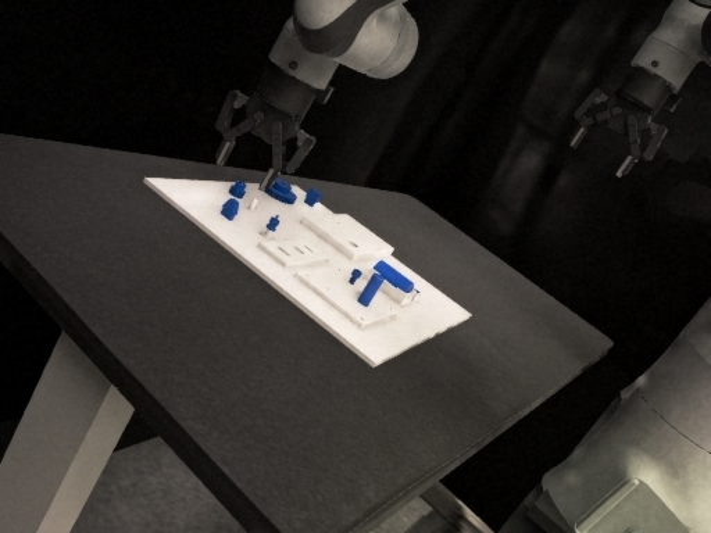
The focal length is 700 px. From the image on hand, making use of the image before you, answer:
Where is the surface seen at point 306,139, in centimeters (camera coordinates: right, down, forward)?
(-6.9, -17.7, 98.2)

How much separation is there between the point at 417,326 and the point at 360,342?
160mm

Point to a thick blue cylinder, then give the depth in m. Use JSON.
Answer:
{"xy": [404, 286], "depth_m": 0.979}

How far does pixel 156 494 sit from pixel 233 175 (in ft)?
3.05

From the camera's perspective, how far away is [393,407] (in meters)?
0.72

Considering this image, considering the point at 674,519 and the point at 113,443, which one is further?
the point at 113,443

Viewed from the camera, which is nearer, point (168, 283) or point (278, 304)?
point (168, 283)

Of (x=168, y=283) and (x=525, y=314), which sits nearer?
(x=168, y=283)

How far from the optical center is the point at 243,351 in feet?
2.17

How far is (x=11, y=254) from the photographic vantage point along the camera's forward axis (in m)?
0.62

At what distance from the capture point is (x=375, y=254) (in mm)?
1105

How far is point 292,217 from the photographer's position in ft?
3.52

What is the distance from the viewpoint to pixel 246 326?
2.321 feet

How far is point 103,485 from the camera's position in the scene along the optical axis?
1622 mm

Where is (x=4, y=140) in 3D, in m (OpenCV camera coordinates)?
(-0.392, -0.141, 0.788)

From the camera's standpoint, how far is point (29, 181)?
73.5cm

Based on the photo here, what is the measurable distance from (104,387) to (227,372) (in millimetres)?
121

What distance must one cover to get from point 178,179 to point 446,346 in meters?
0.43
